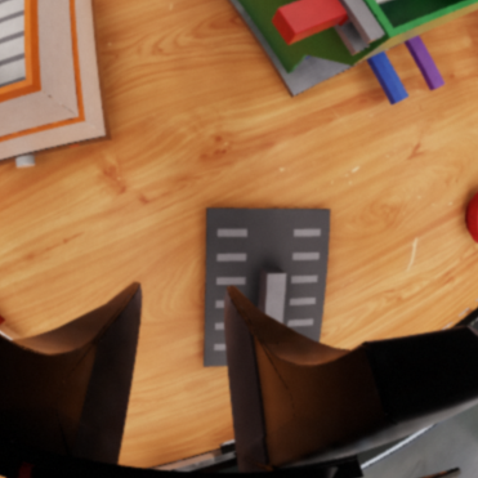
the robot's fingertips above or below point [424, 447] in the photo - above
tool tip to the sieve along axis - 180 millimetres
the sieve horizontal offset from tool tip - 192 millimetres right
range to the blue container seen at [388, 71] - 233 millimetres
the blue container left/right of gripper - right
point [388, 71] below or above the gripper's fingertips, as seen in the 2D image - above
